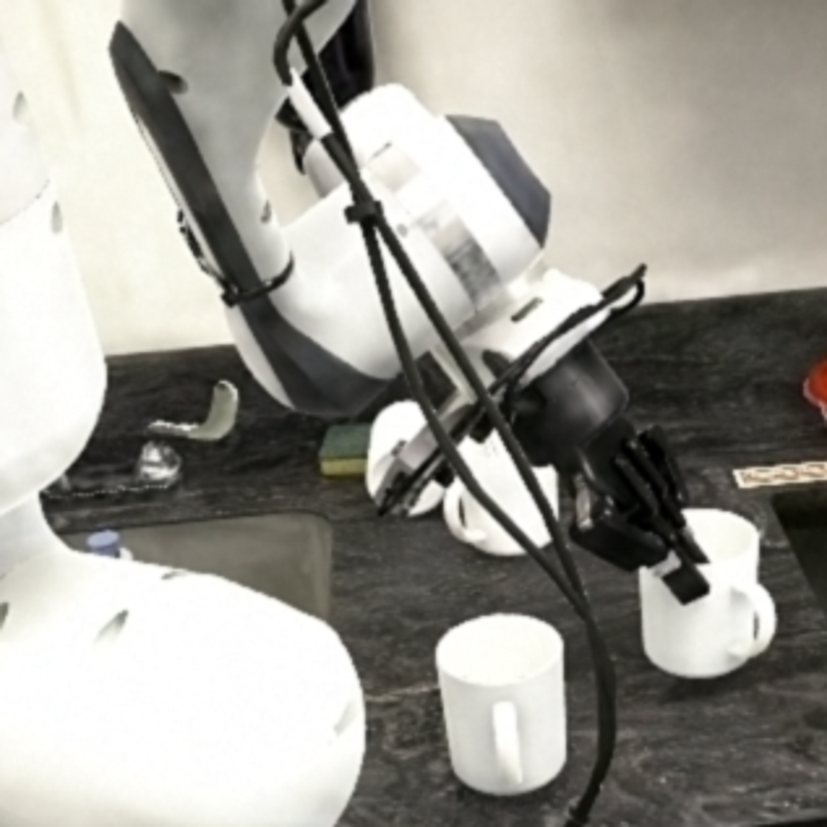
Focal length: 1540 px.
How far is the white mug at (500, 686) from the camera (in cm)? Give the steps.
Real span ≈ 11.2 cm
Opposite edges: (498, 616), (505, 795)
Span in pixels = √((505 - 498)² + (795 - 616)²) = 179 px
Depth = focal length × real span / span in pixels = 1540 × 11.2 / 179 = 96.4 cm
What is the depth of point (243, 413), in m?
1.41
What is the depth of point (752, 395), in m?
1.43
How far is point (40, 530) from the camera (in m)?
0.58
